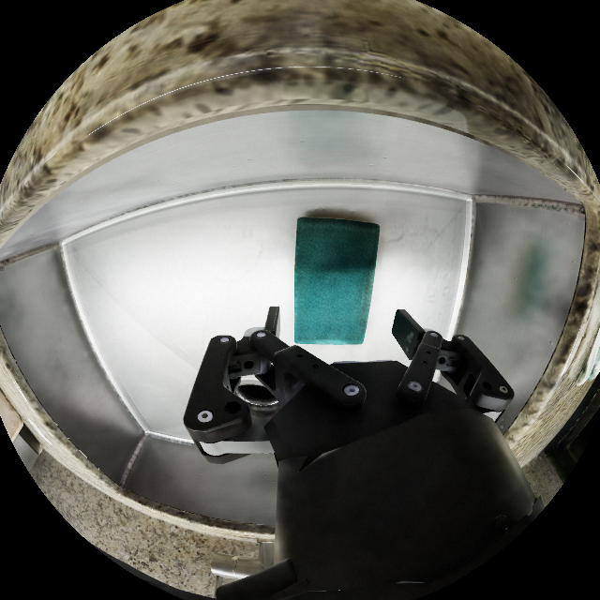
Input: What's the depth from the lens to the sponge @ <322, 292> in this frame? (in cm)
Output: 19.3
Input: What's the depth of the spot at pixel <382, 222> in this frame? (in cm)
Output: 18.7
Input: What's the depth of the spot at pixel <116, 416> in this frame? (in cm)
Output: 25.3
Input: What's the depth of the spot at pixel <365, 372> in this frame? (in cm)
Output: 8.9
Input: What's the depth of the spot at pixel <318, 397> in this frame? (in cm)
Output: 7.6
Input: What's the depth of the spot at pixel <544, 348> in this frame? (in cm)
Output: 9.5
